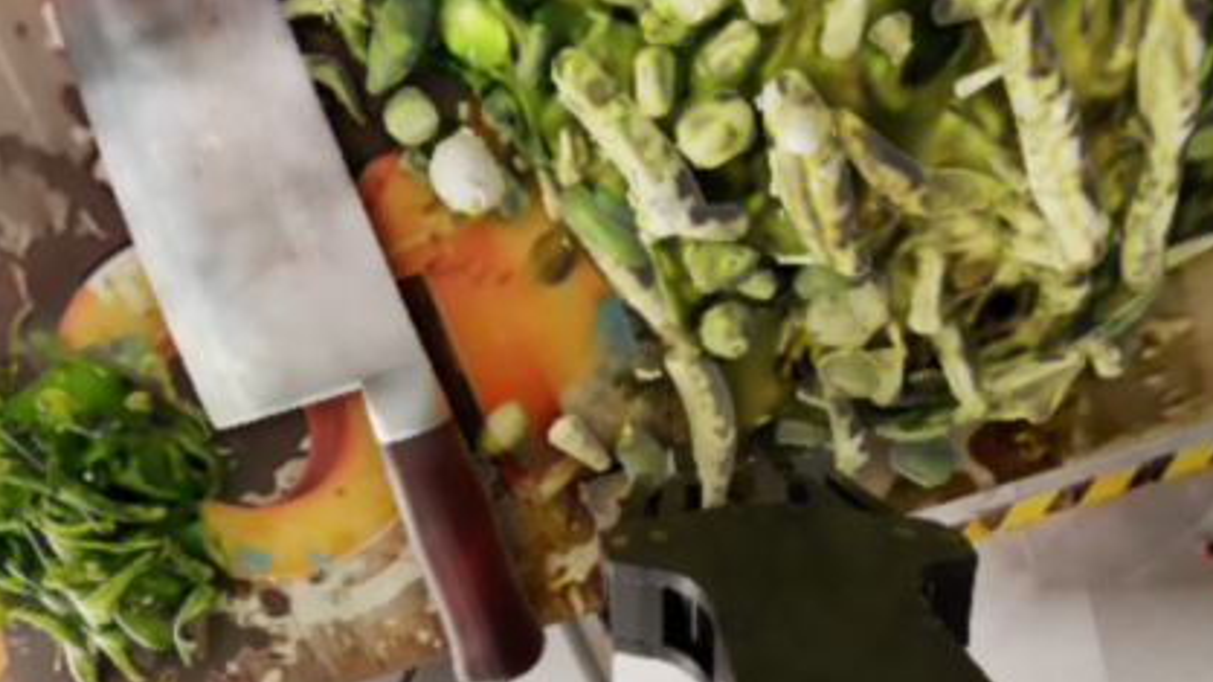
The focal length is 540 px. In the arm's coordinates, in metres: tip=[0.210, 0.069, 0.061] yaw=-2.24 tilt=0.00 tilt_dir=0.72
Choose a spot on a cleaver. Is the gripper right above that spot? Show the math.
Cleaver: pixel (210, 47)
Going straight down, the gripper lands at: (719, 459)
Error right in the picture ≈ -0.175 m
Error up in the picture ≈ 0.150 m
Picture right, in the arm's axes = (cos(yaw), sin(yaw)) = (cos(-2.24), sin(-2.24)) = (-0.620, -0.784)
Picture up, in the arm's axes = (-sin(yaw), cos(yaw)) = (0.784, -0.620)
Move = error right × picture right + error up × picture up = -0.175 × (-0.620, -0.784) + 0.150 × (0.784, -0.620) = (0.226, 0.044) m
Goal = tip + move = (0.210, 0.069) + (0.226, 0.044) = (0.436, 0.113) m
Distance to move = √(0.226² + 0.044²) = 0.230 m
Lined up (within 0.02 m)? 0.230 ≥ 0.02, so no
